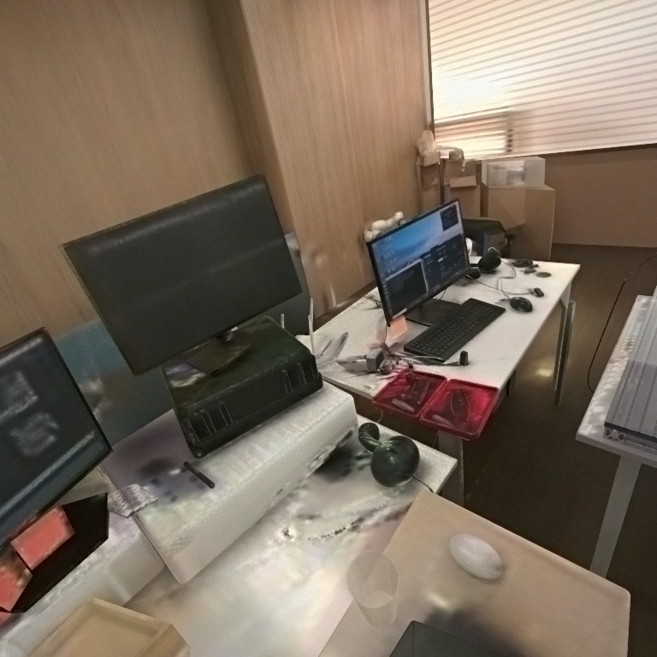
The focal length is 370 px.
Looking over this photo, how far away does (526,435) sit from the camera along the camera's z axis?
1.77 meters

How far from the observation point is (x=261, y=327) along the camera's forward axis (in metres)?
1.10

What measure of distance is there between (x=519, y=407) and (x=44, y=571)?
6.485 ft

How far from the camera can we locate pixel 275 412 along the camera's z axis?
3.086 feet

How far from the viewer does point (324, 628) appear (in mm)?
648

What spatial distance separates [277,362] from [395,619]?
56.6 cm

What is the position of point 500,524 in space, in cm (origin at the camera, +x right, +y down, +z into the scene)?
(67.3, 76.7, 143.5)

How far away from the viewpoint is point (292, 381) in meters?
0.95

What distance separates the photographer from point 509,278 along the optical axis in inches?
66.02

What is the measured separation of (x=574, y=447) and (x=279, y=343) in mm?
1495

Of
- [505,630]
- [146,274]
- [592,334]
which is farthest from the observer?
[592,334]

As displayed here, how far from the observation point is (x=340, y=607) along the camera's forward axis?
671mm

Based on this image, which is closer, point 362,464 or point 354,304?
point 362,464

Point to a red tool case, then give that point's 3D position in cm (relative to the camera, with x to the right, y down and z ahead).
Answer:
(444, 408), at (32.8, 22.6, 104.0)

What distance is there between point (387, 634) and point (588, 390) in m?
1.87

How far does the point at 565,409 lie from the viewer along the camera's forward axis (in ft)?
6.12

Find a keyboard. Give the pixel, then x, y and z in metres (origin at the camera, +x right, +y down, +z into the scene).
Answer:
(467, 324), at (0.524, -0.015, 1.385)

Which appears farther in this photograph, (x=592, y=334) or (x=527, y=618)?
(x=592, y=334)

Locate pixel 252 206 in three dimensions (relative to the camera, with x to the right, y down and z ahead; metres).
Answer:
(-0.189, -0.304, 0.918)
